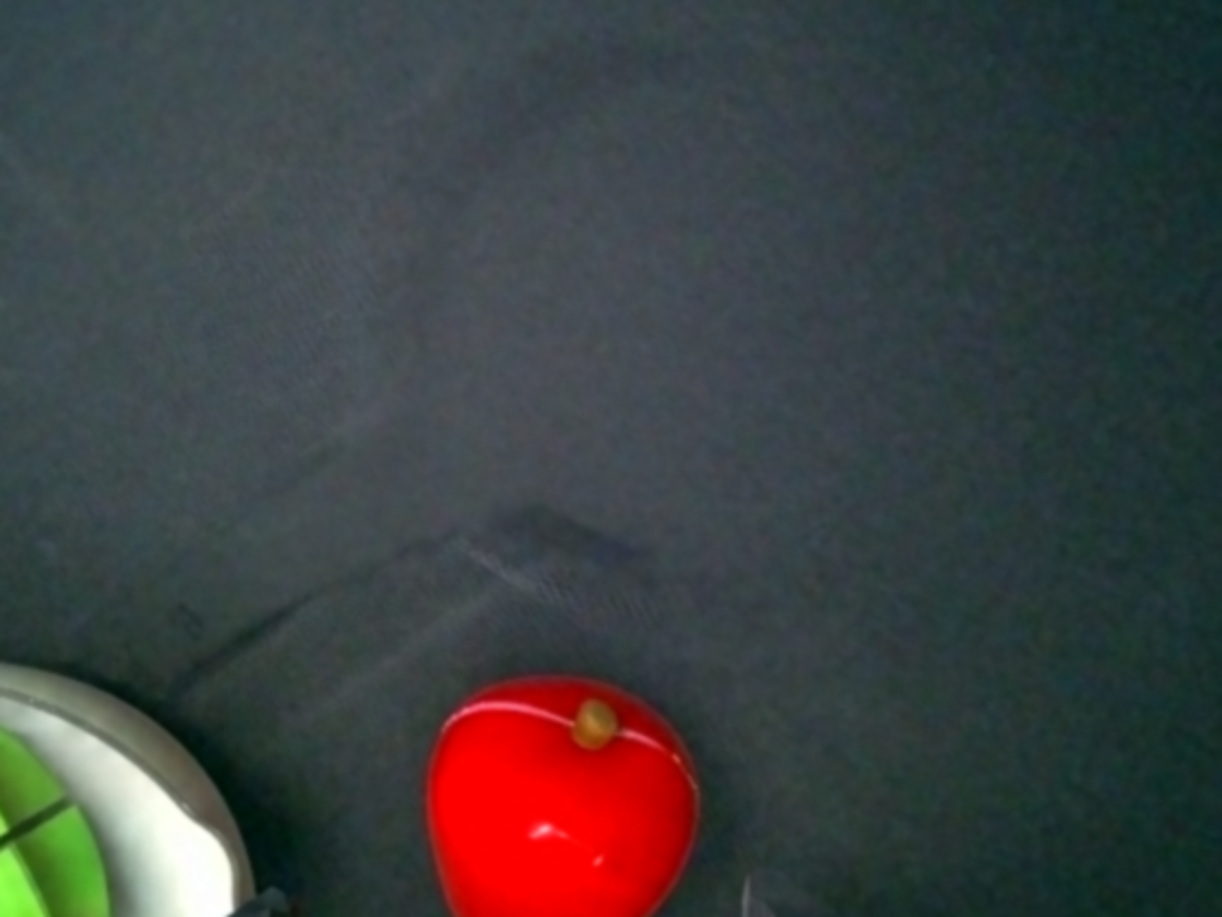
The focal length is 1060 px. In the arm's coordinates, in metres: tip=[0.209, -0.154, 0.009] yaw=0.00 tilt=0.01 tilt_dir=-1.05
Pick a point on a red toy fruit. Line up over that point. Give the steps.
Red toy fruit: at (565, 865)
Going straight down, the gripper lands at: (524, 845)
Offset right in the picture: about 0.007 m
Offset up in the picture: about -0.003 m
Picture right, in the arm's axes = (cos(yaw), sin(yaw)) = (cos(0.00), sin(0.00)) = (1.000, 0.000)
Picture up, in the arm's axes = (-sin(yaw), cos(yaw)) = (0.000, 1.000)
Move = offset right * picture right + offset up * picture up = 0.007 * (1.000, 0.000) + (-0.003) * (0.000, 1.000) = (0.007, -0.003) m
Goal = tip + move = (0.209, -0.154) + (0.007, -0.003) = (0.216, -0.157) m
Distance to move = sqrt(0.007^2 + (-0.003)^2) = 0.008 m
Lined up to begin with (within 0.02 m)? 0.008 < 0.02, so yes
